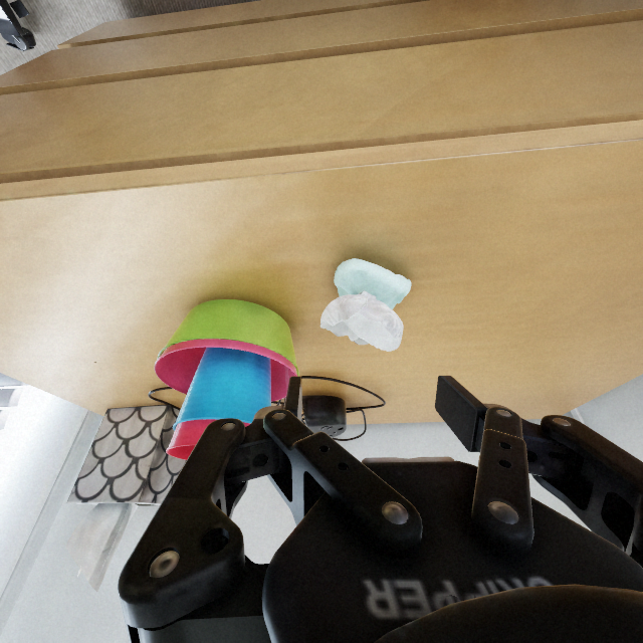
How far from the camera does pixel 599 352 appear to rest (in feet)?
1.019

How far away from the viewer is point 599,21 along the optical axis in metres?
0.294

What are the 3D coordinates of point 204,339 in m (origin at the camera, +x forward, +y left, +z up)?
(0.201, 0.084, -0.013)

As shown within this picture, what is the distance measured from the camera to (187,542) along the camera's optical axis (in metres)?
0.062

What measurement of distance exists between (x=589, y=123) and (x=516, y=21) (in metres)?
0.237

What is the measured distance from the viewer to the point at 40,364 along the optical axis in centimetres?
33.0

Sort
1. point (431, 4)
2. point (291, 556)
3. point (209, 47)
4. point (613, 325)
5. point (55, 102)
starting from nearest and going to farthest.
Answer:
point (291, 556) → point (613, 325) → point (55, 102) → point (209, 47) → point (431, 4)

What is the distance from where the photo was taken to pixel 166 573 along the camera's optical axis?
2.19 inches

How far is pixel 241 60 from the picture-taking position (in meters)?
0.318

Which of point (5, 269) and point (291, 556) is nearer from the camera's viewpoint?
point (291, 556)

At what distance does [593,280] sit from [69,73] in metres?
0.602

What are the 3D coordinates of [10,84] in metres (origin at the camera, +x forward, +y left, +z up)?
(0.340, 0.376, 0.286)

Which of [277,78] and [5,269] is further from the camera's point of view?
[277,78]

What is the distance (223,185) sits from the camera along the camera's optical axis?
0.509 ft

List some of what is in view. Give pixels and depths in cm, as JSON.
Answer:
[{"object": "green bowl", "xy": [250, 322], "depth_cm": 22.0}, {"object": "black cable", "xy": [350, 409], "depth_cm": 44.9}]

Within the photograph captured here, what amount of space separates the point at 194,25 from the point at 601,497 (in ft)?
2.341

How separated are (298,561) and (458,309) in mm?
234

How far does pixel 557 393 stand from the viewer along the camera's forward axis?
0.411 meters
